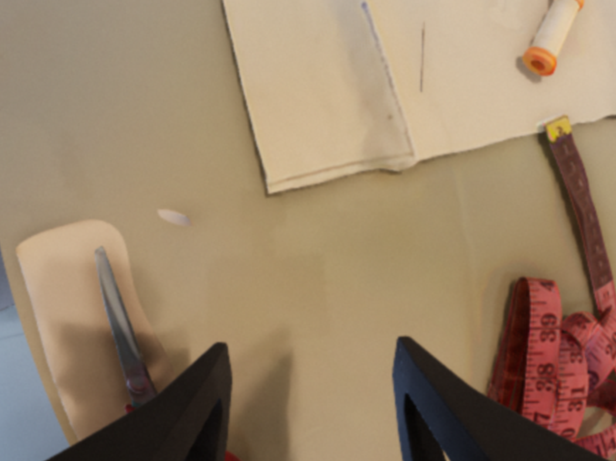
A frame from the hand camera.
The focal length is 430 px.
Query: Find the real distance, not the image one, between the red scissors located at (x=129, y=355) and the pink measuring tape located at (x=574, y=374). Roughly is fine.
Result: 0.21 meters
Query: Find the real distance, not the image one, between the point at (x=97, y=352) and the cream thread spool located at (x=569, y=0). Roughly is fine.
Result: 0.30 meters
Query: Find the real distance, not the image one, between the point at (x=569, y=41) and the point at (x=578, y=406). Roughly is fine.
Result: 0.20 meters
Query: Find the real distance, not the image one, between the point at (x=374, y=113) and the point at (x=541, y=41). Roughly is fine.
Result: 0.10 meters
